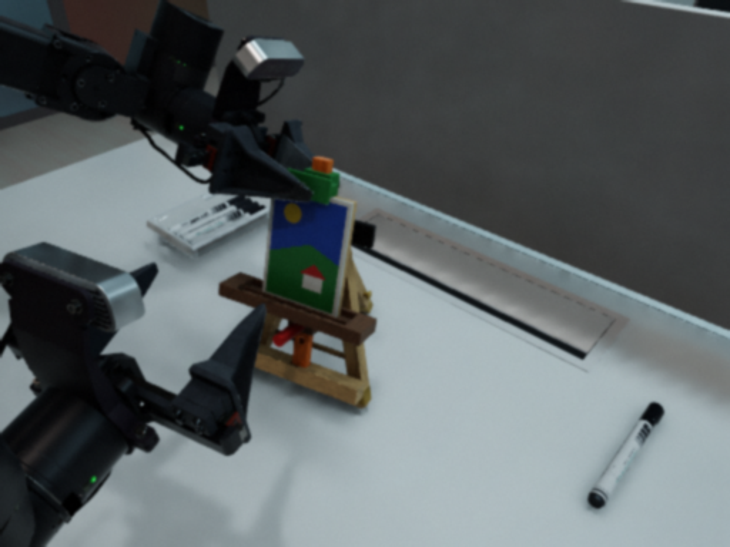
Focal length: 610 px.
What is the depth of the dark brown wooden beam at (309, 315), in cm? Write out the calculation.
Physical size ≈ 15.3 cm
Edges: (219, 284), (370, 336)
Apparent size = √((370 - 219)² + (336 - 284)²) = 160 px
Depth = focal length × physical size / apparent size = 610 × 15.3 / 160 = 58.3 cm
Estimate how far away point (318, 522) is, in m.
0.515
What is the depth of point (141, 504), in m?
0.526
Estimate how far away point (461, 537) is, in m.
0.505
